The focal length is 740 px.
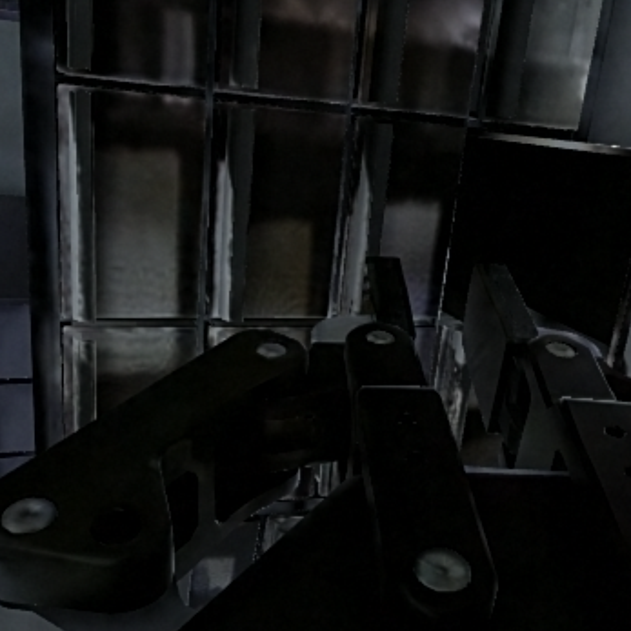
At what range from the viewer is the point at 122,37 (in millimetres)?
214

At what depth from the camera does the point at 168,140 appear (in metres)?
0.225

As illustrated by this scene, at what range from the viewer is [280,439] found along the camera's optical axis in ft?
0.407

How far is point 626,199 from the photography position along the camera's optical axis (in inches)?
9.44

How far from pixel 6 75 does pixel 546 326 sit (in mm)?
467

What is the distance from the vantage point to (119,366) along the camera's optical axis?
0.782 ft

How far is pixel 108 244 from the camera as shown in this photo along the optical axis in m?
0.227

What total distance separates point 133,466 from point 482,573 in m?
0.045

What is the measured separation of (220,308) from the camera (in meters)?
0.240

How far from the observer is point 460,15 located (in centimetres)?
24.2

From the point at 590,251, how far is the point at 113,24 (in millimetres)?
168

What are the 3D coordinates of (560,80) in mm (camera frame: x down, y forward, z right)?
(-81, 259, 86)

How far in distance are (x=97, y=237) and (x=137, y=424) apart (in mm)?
138

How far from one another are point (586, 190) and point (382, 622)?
0.218 m

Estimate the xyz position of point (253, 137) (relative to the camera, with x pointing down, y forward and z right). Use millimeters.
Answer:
(-52, 223, -18)

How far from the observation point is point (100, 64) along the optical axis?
214 mm

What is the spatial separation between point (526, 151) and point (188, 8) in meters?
0.143

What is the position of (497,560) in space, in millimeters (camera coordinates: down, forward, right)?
(29, 83, 21)
